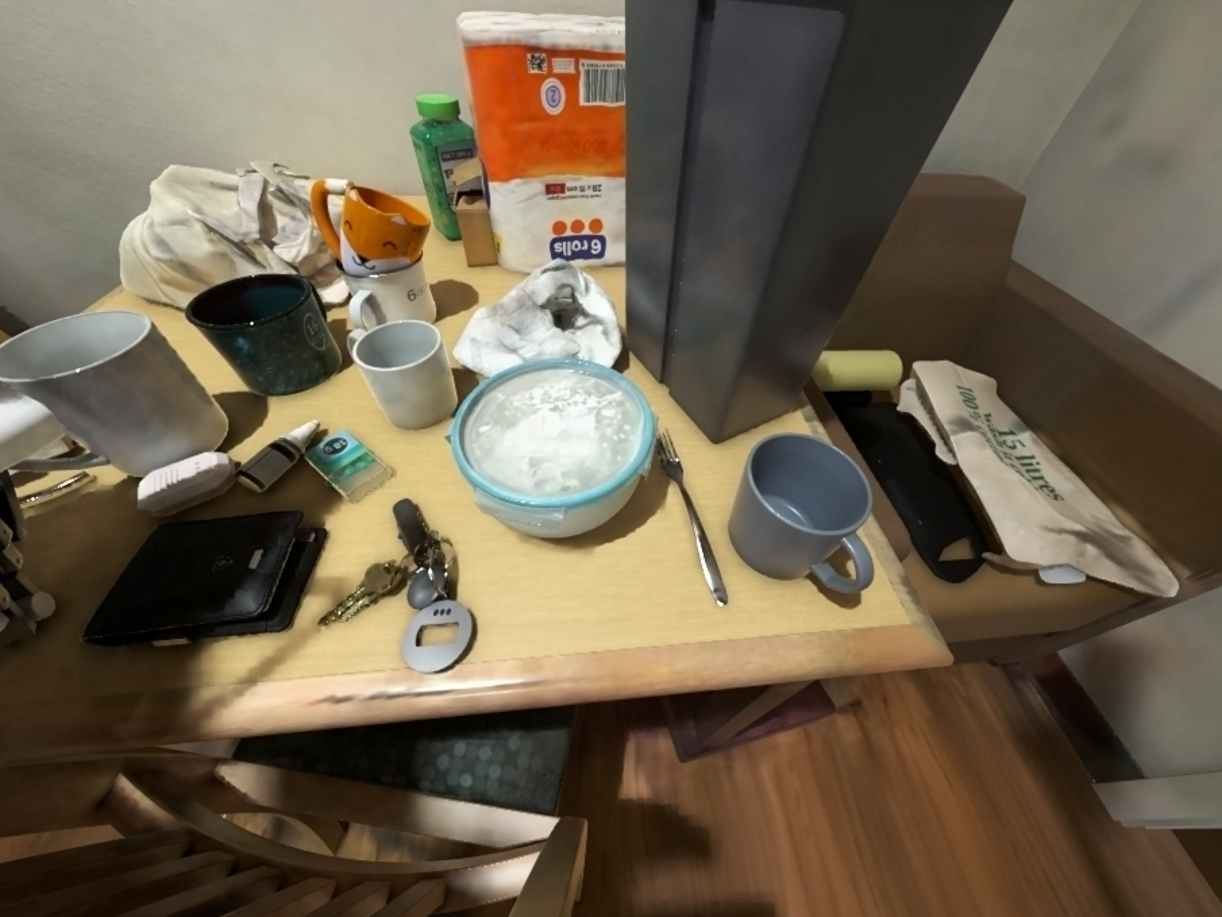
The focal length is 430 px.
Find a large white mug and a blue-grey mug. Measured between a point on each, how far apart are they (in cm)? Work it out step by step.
Large white mug: at (105, 363), depth ≈ 30.7 cm
Blue-grey mug: at (787, 524), depth ≈ 28.3 cm
Offset across the image ≈ 49.4 cm
Depth offset = 30.7 − 28.3 = 2.4 cm
Total distance = √(offset across the image² + depth offset²) = √(49.4² + 2.4²) = 49.5 cm
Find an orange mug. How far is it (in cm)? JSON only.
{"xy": [377, 238], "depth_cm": 45.4}
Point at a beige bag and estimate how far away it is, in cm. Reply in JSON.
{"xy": [1067, 530], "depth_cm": 62.7}
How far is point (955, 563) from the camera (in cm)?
66.4
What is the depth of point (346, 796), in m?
0.480
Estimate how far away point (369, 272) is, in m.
0.476
